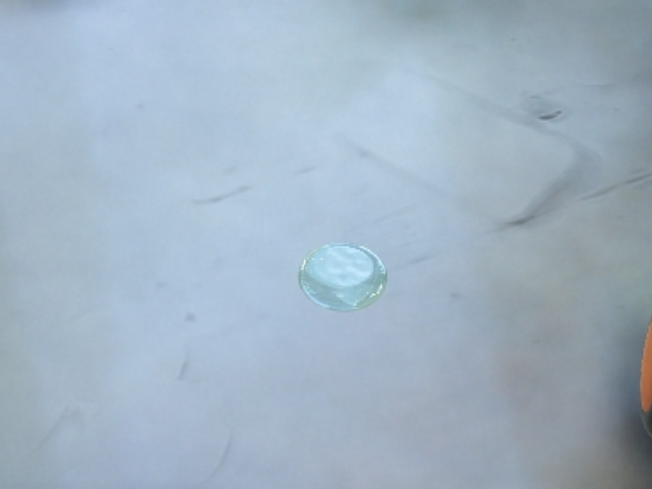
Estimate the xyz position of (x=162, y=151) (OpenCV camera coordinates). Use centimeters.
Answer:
(-3.9, -2.2, 34.8)

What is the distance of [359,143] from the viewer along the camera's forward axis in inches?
13.90

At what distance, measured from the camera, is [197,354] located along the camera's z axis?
0.299 metres

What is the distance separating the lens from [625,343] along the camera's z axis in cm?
30.6

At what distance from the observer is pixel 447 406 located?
0.291m

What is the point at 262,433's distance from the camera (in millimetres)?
284

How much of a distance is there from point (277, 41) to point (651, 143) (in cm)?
9.9

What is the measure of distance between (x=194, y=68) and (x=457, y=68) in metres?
0.067

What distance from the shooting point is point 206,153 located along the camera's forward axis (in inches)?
13.70

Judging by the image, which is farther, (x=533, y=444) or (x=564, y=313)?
(x=564, y=313)

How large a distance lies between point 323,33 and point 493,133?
0.058 m

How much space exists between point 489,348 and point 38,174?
0.113 m

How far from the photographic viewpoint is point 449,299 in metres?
0.314

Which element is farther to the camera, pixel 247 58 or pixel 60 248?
pixel 247 58

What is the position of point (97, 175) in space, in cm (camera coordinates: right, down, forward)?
(-5.3, -1.6, 34.0)

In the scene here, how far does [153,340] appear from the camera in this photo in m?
0.301

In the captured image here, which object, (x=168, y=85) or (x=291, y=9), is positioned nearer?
(x=168, y=85)

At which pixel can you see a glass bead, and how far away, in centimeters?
[328, 269], 30.7 centimeters
